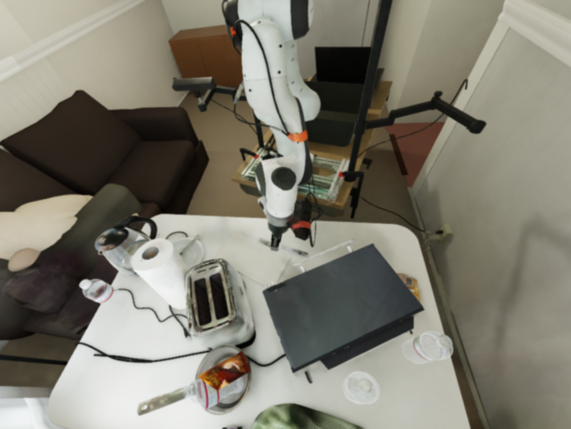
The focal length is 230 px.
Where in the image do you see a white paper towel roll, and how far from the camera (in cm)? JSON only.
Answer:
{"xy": [158, 271], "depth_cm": 62.0}

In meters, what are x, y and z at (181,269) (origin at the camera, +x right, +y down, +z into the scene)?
(-0.327, 0.170, 0.700)

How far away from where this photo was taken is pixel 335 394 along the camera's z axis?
66.3 cm

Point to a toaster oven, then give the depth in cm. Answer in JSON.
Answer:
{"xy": [324, 297], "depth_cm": 62.6}

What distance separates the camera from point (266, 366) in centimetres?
70.6

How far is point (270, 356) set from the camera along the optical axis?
2.372 ft

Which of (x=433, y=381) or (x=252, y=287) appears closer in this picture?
(x=433, y=381)

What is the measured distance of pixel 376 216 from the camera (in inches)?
75.93

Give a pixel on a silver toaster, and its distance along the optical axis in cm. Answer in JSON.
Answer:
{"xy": [213, 316], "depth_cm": 63.0}

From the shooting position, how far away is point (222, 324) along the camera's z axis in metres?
0.617

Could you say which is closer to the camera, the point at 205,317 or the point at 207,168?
the point at 205,317

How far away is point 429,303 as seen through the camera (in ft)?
2.624

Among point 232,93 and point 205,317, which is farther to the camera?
point 232,93

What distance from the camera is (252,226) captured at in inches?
40.46

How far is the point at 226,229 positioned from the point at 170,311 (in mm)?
386

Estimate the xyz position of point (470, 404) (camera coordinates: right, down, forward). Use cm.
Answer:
(89.2, 92.3, 122.2)

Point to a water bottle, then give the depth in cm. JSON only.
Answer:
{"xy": [98, 287], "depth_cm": 71.4}

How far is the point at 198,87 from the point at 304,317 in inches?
35.81

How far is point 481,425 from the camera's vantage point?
3.857ft

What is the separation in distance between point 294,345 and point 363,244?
20.07 inches

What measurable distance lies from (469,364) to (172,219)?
170.5 centimetres

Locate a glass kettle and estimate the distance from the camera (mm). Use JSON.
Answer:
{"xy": [128, 238], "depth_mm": 793}
